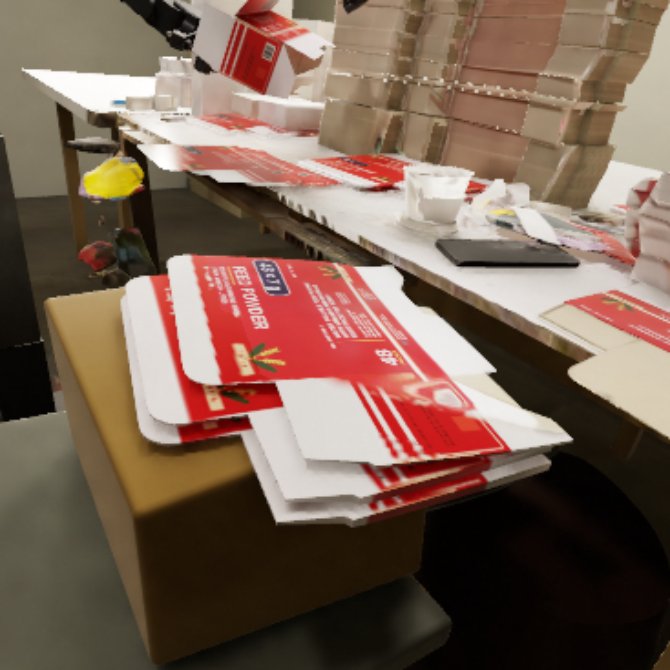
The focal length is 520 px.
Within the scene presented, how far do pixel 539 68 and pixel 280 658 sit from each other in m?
0.96

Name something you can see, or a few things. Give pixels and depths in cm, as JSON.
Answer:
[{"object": "open cardboard box", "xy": [269, 39], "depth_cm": 86.3}, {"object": "red box blanks", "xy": [349, 340], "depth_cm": 43.8}]

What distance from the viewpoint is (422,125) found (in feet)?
3.53

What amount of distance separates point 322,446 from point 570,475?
50.1 centimetres

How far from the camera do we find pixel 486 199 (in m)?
0.80

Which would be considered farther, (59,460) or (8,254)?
(8,254)

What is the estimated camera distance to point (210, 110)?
1463 millimetres

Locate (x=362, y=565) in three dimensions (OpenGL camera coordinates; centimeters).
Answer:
(2.3, -19.5, -44.9)

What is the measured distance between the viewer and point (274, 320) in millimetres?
448

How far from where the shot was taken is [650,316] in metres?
0.51

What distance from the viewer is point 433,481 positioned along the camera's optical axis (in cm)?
32.4

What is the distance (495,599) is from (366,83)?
99.6cm

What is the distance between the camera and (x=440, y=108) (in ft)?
3.51

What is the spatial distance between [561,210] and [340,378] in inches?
24.45

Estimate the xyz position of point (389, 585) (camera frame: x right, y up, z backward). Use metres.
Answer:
(0.051, -0.233, -0.494)

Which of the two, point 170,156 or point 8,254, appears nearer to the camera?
point 8,254

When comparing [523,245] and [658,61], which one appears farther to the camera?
[658,61]

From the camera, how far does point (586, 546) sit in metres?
0.59
